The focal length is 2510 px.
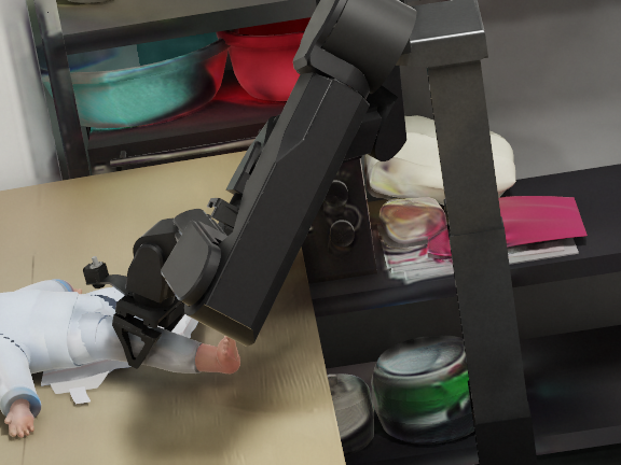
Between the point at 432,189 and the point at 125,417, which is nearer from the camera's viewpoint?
the point at 125,417

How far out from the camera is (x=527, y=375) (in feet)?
15.411

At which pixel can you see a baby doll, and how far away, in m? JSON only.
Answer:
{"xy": [47, 332], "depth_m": 3.449}

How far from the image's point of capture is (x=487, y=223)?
3382 millimetres

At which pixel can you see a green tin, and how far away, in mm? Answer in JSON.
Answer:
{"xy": [414, 407], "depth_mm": 4446}

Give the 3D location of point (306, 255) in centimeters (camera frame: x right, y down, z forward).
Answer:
(-0.7, 4.1, 438.8)

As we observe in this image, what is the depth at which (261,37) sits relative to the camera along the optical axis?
14.075 ft

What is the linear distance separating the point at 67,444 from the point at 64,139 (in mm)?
1019

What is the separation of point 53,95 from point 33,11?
465mm

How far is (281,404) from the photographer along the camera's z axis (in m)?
3.318

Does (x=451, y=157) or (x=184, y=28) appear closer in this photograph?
(x=451, y=157)

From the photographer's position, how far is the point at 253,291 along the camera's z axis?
10.002 feet

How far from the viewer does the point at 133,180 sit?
4.196m

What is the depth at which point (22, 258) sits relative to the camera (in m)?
3.945

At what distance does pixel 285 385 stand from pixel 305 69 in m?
0.481

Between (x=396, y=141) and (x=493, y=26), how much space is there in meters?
0.915

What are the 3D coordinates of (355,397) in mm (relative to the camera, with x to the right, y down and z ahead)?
(80, 295, 4469)

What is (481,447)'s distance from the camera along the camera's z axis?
11.493 ft
